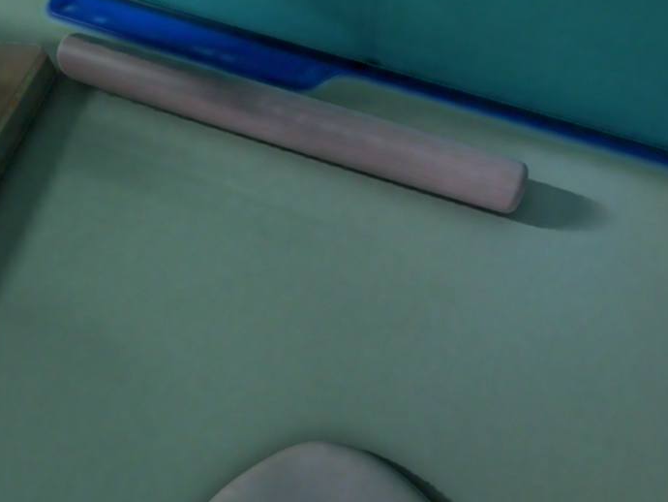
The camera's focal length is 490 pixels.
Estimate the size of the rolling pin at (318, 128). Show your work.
Physical span ≈ 24.1 cm
Endpoints: (58, 50), (524, 190)
Span in the image = √((524 − 58)² + (190 − 50)²) = 487 px
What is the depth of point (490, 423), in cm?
18.1
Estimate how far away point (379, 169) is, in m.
0.226
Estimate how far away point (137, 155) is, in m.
0.245
